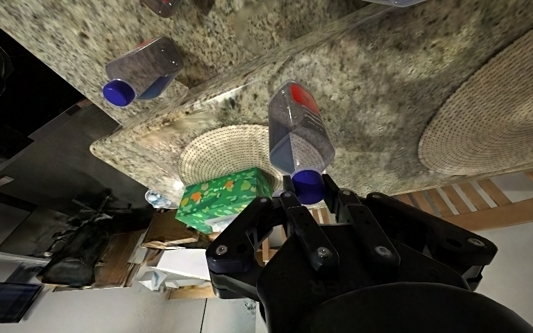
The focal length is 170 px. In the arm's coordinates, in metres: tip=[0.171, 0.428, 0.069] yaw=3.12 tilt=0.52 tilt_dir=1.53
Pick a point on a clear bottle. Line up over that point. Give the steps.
Clear bottle: pixel (155, 75)
Where the gripper would land: (290, 108)
Error right in the image ≈ -0.208 m
Error up in the image ≈ 0.052 m
Image right, in the arm's axes = (cos(yaw), sin(yaw)) = (cos(3.12), sin(3.12)) = (-1.000, 0.022)
Image up, in the arm's axes = (-sin(yaw), cos(yaw)) = (-0.022, -1.000)
Move = error right × image right + error up × image up = -0.208 × (-1.000, 0.022) + 0.052 × (-0.022, -1.000) = (0.207, -0.057) m
Goal = tip + move = (0.171, 0.428) + (0.207, -0.057) = (0.378, 0.371) m
Length of the move = √(0.207² + (-0.057)²) = 0.215 m
Lined up before the move (within 0.02 m)? 0.215 ≥ 0.02, so no
